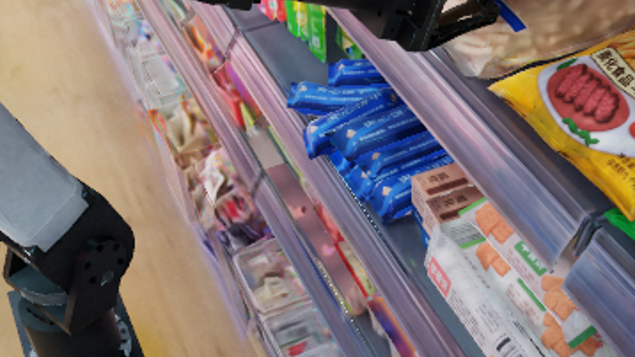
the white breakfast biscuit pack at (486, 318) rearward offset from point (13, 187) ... 36.7 cm
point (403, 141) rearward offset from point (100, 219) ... 54.7 cm
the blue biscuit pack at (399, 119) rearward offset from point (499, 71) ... 39.9 cm
